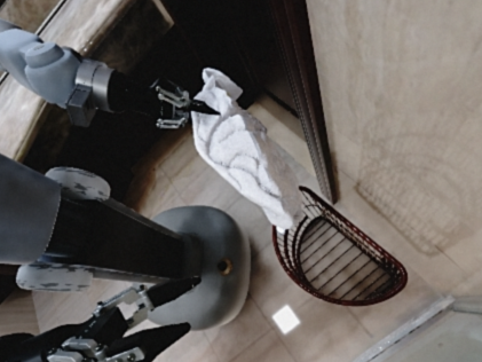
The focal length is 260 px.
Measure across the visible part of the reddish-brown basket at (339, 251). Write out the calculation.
Physical span: about 23.3 cm
Opposite edges: (307, 292), (359, 227)
Span in the image = sqrt((359 - 307)^2 + (292 - 227)^2) = 83 px
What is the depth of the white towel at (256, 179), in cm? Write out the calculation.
Physical span: about 31.7 cm
Opposite edges: (201, 91), (288, 229)
Span in the image = sqrt((288 - 201)^2 + (229 - 91)^2) = 163 px
Distance from the camera = focal length * physical span / span in the image = 260 * 31.7 / 163 = 50.6 cm
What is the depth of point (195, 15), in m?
1.02
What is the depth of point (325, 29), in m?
0.40
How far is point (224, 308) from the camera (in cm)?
103.2
